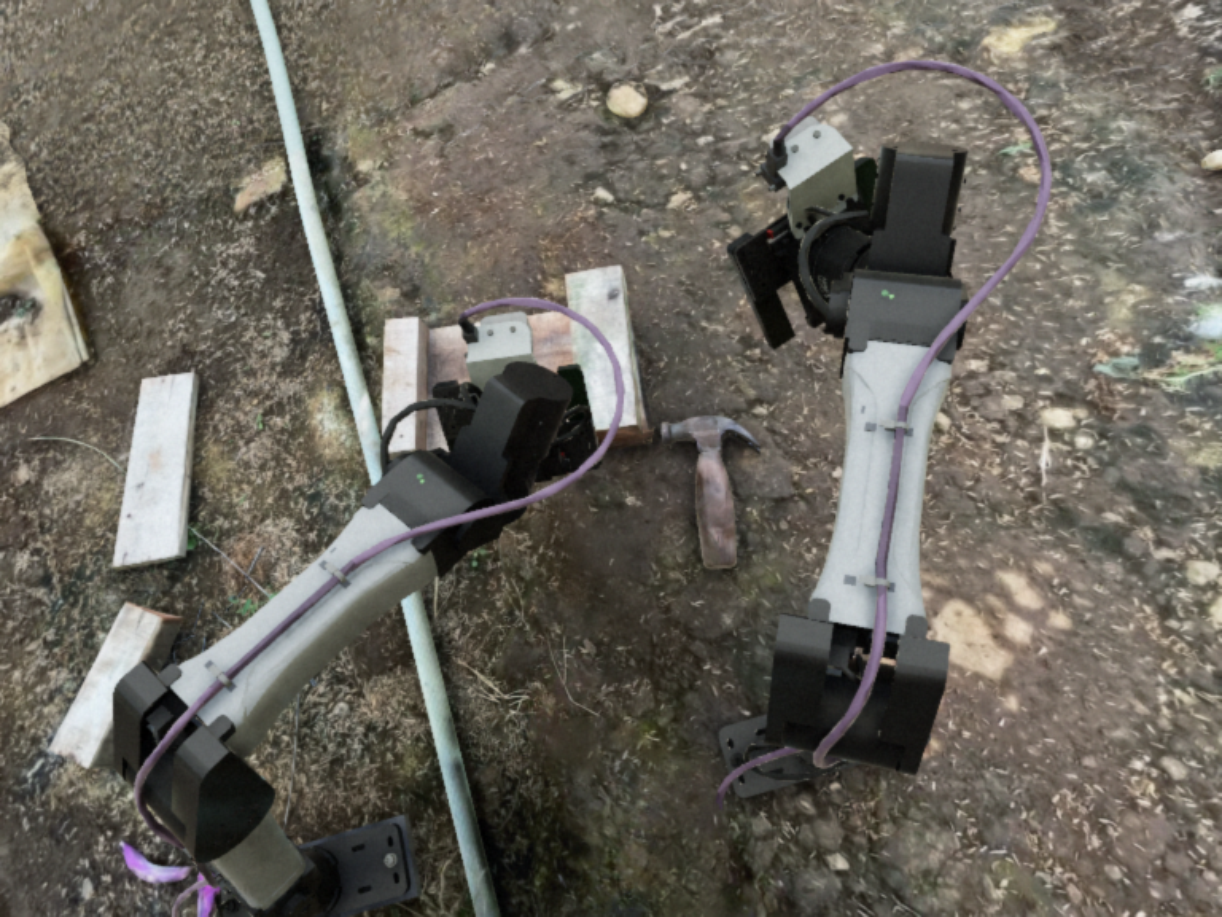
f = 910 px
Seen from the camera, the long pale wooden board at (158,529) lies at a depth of 1140mm.
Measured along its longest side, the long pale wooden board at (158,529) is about 261mm.
